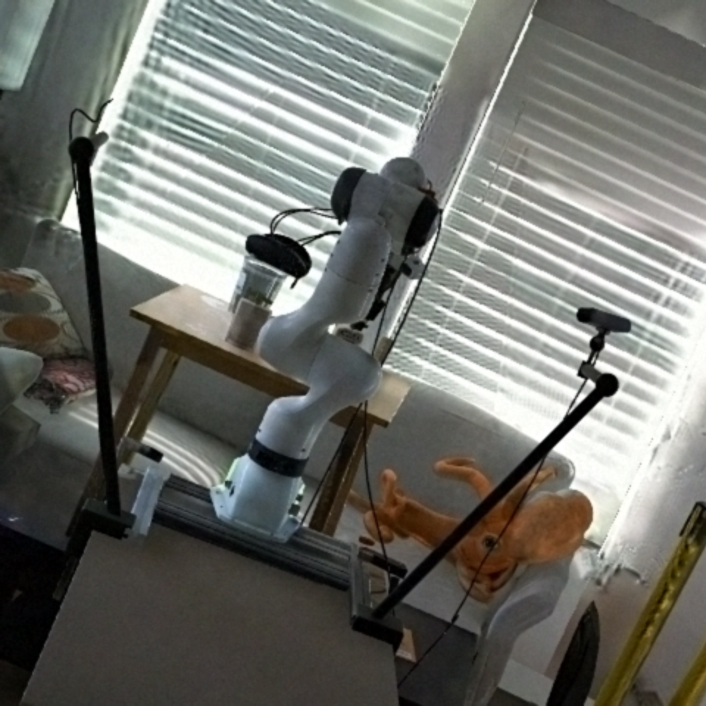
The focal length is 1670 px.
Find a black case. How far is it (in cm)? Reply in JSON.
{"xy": [259, 250], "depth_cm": 395.8}
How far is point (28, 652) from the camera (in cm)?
374.4
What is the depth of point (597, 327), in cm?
350.0
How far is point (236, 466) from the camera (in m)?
3.30
